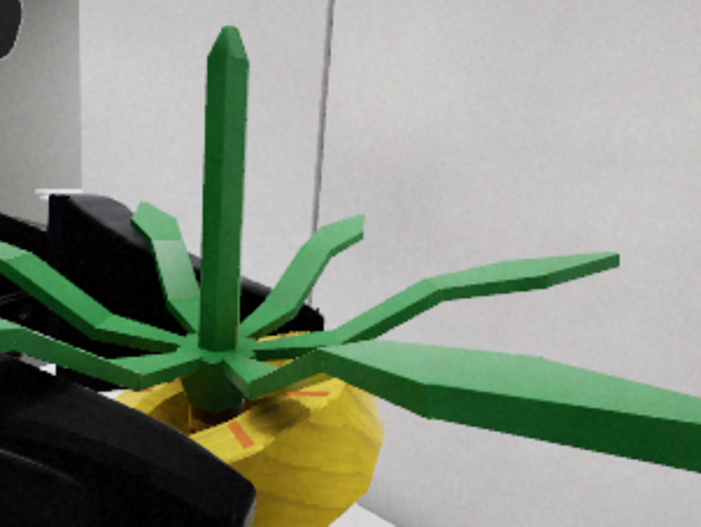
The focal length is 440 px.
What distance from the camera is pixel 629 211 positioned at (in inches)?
11.41

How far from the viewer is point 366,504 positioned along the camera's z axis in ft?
1.342

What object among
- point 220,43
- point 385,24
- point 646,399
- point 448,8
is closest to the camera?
point 646,399

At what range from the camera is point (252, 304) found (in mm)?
97

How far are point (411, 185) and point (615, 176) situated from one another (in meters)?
0.123

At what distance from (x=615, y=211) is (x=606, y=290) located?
47 millimetres

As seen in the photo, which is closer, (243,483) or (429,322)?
(243,483)

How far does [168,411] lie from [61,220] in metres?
0.056

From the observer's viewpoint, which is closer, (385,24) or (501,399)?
(501,399)

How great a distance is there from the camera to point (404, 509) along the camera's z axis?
0.392 meters

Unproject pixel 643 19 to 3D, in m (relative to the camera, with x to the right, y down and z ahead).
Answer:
(0.148, -0.134, 0.272)

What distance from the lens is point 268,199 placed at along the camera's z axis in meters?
0.408

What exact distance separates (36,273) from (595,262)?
9.0 centimetres

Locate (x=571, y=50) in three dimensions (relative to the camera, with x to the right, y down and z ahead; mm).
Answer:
(120, -128, 288)

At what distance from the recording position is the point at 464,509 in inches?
14.41

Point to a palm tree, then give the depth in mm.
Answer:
(469,383), 28 mm

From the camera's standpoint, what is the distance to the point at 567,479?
0.329 meters

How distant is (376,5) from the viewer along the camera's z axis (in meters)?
0.338
